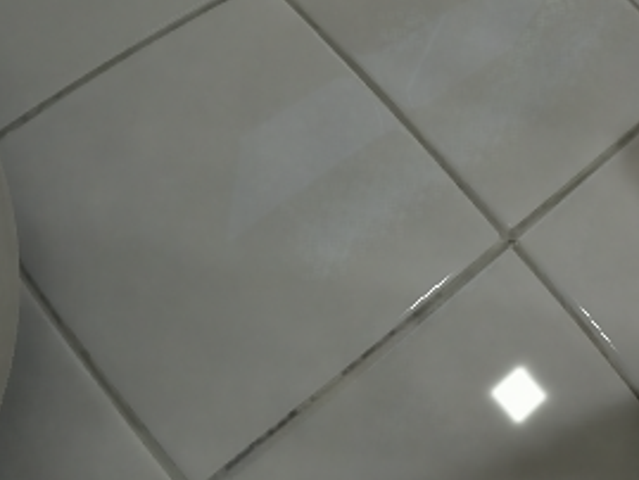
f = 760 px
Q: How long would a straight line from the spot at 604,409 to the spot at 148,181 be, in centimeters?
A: Approx. 14.1 centimetres.
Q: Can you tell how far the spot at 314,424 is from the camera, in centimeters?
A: Approx. 18.6 centimetres.
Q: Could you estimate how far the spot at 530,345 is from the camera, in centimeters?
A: Approx. 20.2 centimetres.
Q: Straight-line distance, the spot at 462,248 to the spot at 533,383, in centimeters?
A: Approx. 4.2 centimetres.
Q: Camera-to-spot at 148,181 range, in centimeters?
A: Approx. 20.2 centimetres.
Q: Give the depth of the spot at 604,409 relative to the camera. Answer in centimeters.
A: Approx. 19.9 centimetres.
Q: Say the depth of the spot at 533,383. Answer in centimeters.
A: Approx. 19.8 centimetres.
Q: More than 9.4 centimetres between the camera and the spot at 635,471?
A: Yes.
